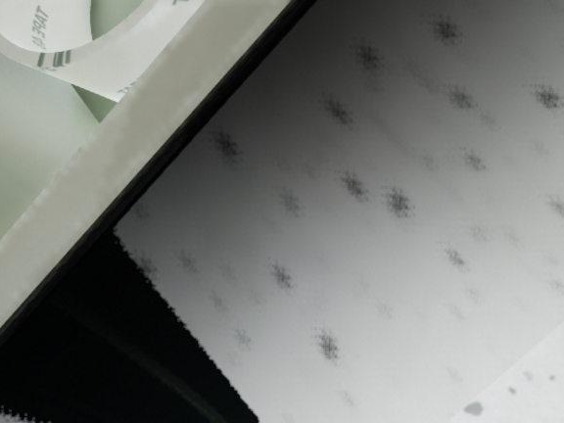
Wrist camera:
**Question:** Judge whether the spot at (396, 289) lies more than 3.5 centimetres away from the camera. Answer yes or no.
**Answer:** yes

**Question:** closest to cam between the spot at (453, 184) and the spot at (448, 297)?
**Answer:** the spot at (453, 184)

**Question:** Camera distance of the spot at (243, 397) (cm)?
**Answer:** The spot at (243, 397) sits about 6.9 centimetres away.

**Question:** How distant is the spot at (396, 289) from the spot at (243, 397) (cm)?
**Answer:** That's roughly 1.9 centimetres.

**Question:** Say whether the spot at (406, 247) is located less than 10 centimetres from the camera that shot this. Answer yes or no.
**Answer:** yes

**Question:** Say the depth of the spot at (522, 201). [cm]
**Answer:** It's 7.9 centimetres away.

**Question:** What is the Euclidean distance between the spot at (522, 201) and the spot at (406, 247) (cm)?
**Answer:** They're about 2.0 centimetres apart.

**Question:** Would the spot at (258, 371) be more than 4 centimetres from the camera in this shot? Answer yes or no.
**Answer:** yes

